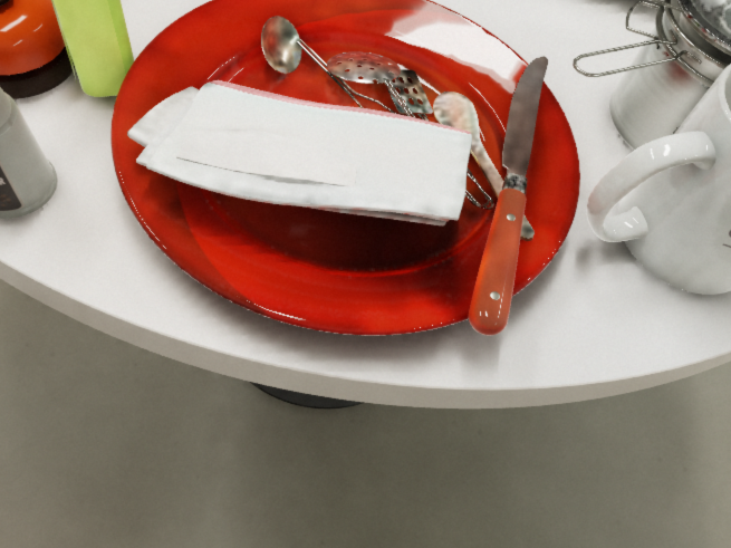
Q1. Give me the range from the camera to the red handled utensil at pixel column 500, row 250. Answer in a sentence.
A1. It's roughly 31.2 centimeters from the lens.

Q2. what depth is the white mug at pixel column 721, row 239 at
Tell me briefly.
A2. Depth: 32.2 centimeters.

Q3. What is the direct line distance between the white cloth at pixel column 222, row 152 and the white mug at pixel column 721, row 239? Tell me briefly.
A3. About 24.9 centimeters.

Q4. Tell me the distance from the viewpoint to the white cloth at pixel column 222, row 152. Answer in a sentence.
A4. It's 30.8 centimeters away.

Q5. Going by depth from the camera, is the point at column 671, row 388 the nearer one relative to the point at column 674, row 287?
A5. no

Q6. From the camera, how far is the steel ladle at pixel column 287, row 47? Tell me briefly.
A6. 40.4 centimeters.

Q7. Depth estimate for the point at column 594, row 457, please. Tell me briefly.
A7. 108.5 centimeters, roughly.

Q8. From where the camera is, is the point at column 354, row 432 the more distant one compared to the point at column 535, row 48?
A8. yes

